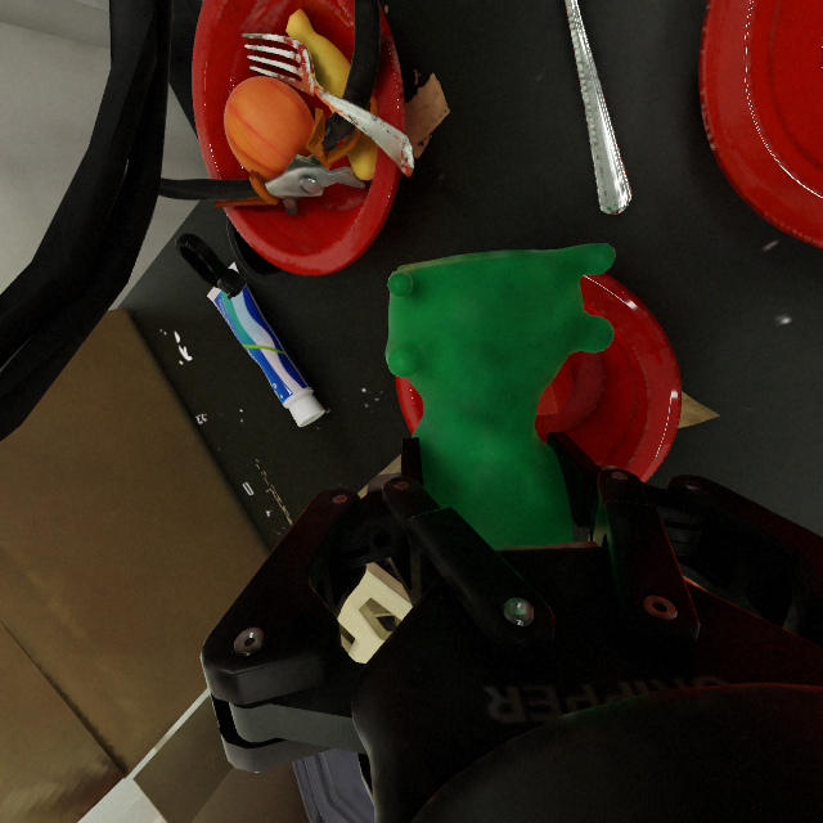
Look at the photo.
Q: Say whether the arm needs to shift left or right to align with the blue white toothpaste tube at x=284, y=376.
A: left
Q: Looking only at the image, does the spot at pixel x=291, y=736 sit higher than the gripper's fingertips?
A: no
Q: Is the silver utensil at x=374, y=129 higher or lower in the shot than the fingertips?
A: higher
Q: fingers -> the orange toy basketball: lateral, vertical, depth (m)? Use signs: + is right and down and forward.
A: -0.114, -0.164, 0.144
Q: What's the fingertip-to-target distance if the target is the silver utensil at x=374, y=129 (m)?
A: 0.163
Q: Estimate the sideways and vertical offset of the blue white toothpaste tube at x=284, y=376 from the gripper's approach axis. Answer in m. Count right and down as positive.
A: -0.146, 0.022
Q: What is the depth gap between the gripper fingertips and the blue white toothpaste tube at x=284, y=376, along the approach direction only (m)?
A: 0.220
